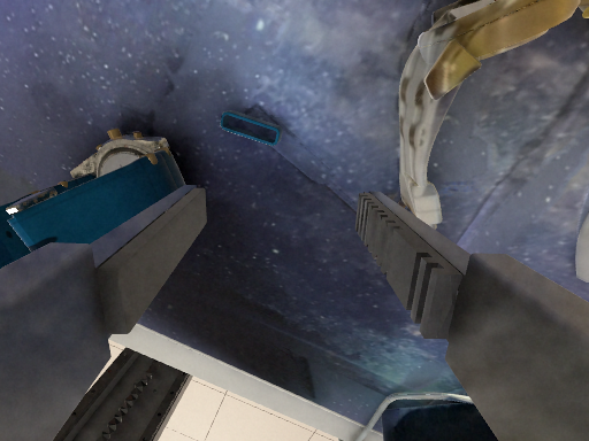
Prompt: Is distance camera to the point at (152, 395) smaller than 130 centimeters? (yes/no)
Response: Yes

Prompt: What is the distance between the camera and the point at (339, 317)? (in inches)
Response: 8.1 inches

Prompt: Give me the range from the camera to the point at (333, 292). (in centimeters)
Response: 19.9 centimeters

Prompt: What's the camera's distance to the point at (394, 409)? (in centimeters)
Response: 22.8 centimeters

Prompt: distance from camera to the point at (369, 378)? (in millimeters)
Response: 224 millimeters

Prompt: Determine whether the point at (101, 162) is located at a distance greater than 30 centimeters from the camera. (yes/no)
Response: No

